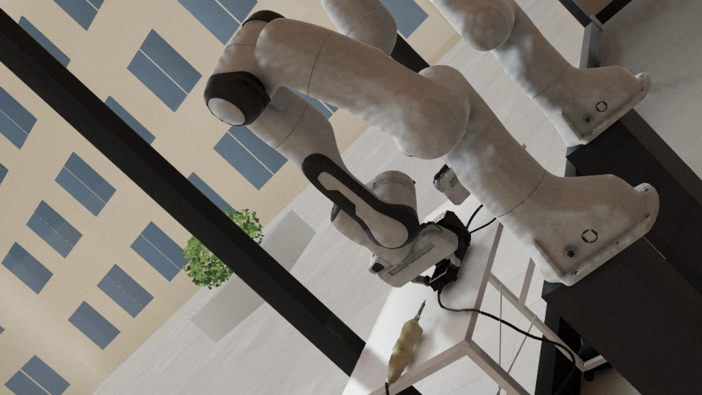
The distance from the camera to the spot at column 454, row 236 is 1.38 m.
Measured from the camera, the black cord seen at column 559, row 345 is 1.24 m away.
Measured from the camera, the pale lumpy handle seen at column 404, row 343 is 1.31 m away.
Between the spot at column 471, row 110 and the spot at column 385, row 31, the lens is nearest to the spot at column 471, row 110.
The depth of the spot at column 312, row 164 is 1.21 m.
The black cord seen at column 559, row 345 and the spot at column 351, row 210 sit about 0.46 m from each other.
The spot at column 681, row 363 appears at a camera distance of 1.06 m.
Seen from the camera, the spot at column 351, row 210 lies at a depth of 1.24 m.
